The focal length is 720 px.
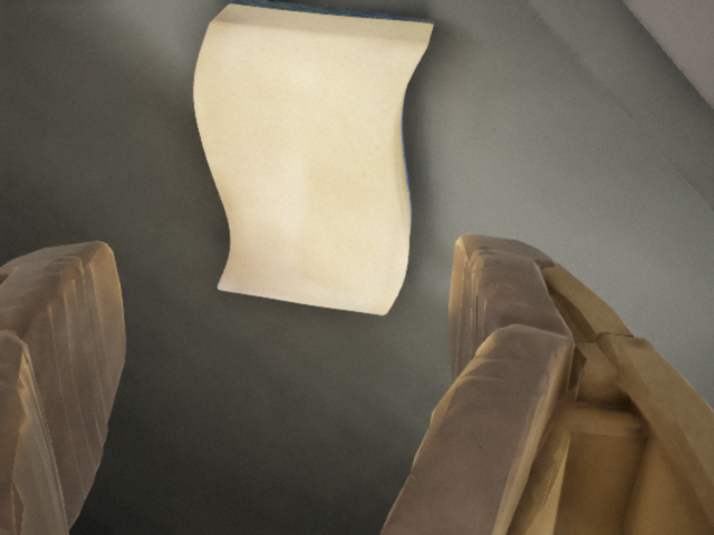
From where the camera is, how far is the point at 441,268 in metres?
0.30

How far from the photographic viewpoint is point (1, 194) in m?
0.32

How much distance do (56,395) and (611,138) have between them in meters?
0.22

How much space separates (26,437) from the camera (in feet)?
0.21

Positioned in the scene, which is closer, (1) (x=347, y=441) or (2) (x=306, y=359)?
(2) (x=306, y=359)

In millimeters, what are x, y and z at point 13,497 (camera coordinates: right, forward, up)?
(-27, 57, -18)

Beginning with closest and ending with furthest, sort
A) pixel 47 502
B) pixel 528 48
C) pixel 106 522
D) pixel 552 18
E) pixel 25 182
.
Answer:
pixel 47 502 < pixel 552 18 < pixel 528 48 < pixel 25 182 < pixel 106 522

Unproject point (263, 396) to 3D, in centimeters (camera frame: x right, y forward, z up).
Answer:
(-4.7, 36.6, -6.6)

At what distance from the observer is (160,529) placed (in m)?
0.45

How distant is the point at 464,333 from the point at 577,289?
2.1 centimetres

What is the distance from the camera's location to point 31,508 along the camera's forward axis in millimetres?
62

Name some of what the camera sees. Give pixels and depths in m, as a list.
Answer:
- yellow sponge (331,148): 0.246 m

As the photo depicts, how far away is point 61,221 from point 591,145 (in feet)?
0.74

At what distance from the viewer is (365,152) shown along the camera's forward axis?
0.25 meters

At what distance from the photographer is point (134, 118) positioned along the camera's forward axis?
0.28 m

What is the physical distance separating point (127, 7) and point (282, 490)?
270mm

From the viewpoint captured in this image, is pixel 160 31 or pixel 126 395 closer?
pixel 160 31

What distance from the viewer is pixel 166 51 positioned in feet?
0.87
